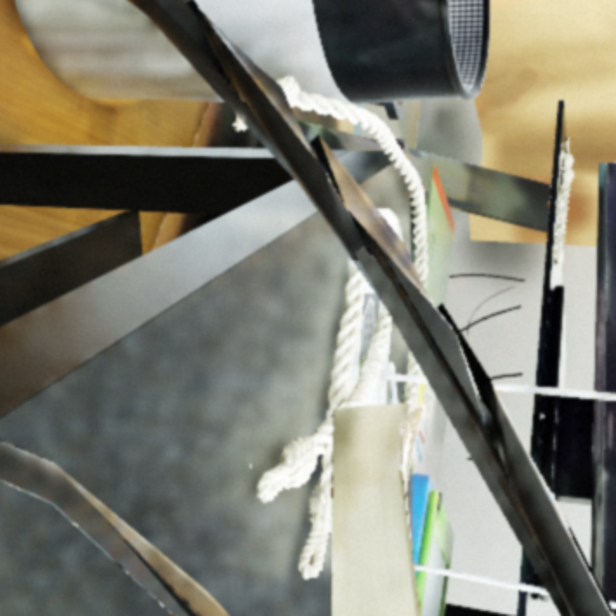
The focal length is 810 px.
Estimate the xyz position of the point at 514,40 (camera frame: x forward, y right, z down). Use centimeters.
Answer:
(152.0, 40.1, -51.8)

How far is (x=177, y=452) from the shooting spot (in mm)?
325

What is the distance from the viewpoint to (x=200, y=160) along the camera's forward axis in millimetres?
676

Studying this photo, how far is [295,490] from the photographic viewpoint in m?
0.46

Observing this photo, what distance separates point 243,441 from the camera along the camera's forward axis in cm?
38.6

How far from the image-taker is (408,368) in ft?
2.26

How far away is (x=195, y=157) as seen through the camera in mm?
677

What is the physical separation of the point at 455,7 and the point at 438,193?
36.8 cm

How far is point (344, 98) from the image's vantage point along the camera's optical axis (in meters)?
0.86

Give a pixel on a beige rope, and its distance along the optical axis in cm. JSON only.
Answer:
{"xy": [391, 143], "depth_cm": 57.9}

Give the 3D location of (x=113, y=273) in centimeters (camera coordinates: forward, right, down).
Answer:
(35.4, -8.3, -1.6)

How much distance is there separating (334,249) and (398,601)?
0.36 m

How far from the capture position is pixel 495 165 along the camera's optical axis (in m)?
1.72

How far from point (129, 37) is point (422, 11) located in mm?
318

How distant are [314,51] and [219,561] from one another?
0.56 m

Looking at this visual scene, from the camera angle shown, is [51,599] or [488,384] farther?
[51,599]

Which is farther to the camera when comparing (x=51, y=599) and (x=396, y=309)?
(x=51, y=599)
